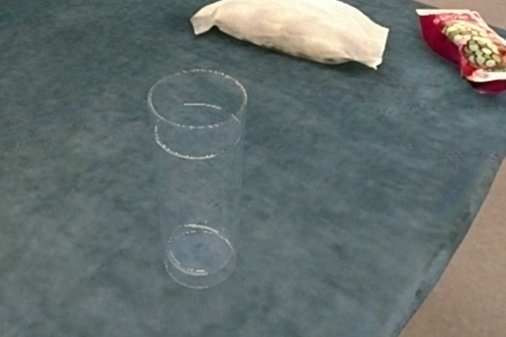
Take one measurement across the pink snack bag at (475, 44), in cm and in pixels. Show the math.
True span ≈ 5.1 cm
Edge pixels: (456, 65), (490, 29)
Span in the image = √((490 - 456)² + (65 - 29)²) = 50 px
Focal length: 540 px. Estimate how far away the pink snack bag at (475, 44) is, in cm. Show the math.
Distance from the camera = focal length · true span / span in the image = 540 · 5.1 / 50 = 55.1 cm
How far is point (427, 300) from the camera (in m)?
1.21
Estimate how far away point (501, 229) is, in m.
1.38
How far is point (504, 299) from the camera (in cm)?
122.0
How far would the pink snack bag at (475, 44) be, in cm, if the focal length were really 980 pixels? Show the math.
Distance from the camera = focal length · true span / span in the image = 980 · 5.1 / 50 = 100.0 cm
